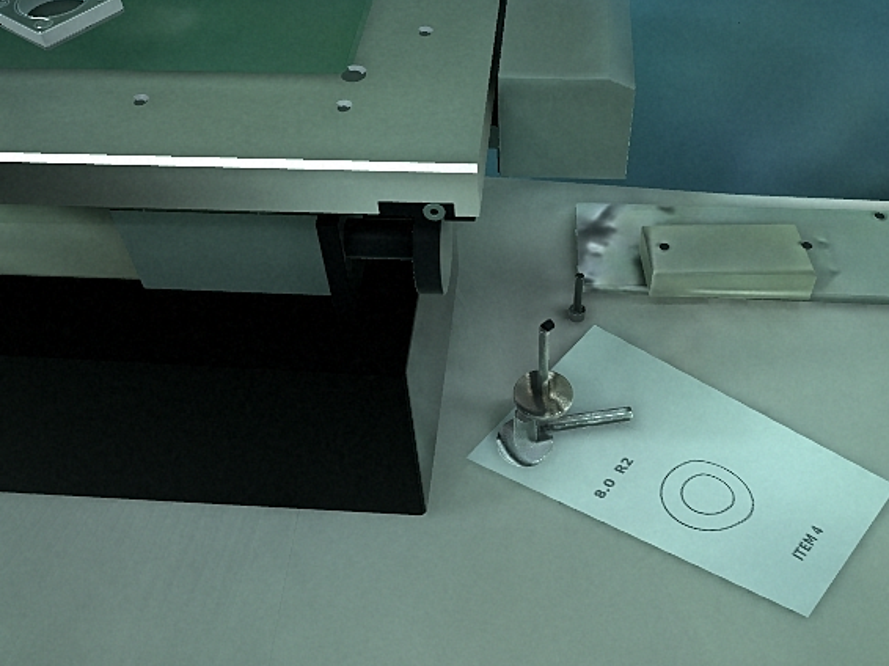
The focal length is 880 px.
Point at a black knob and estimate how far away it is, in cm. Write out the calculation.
Position in the image: (432, 275)
Opposite edges: (345, 256), (451, 256)
Size in the image = 451 - 345 = 106 px
True size ≈ 4.9 cm
Distance from the camera = focal length · true size / size in the image = 880 · 4.9 / 106 = 40.7 cm
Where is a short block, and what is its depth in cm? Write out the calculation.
Position in the image: (676, 252)
Opposite edges: (642, 262), (810, 262)
Size in the image = 810 - 642 = 168 px
True size ≈ 11.0 cm
Distance from the camera = focal length · true size / size in the image = 880 · 11.0 / 168 = 57.6 cm
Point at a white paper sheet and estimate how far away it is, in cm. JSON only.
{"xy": [671, 470], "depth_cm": 51.4}
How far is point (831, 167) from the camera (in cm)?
131.3
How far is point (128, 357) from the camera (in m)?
0.409
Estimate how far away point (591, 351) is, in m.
0.577
